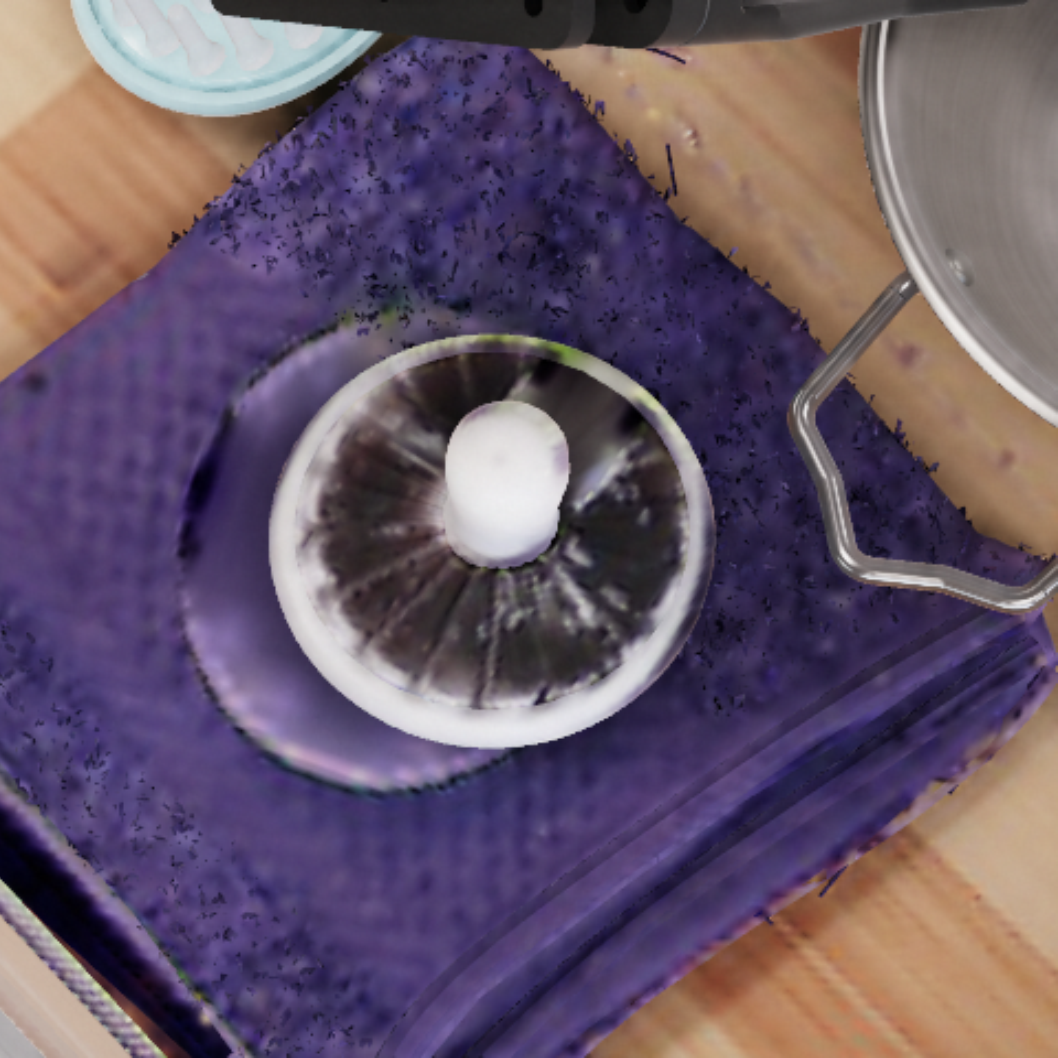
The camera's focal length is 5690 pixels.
Find the true width of the round knobbed disc at column 435, row 560. Use centimeters. Use a full sentence. Answer: A gripper closing on the round knobbed disc at column 435, row 560 needs an opening of about 4.8 centimeters.
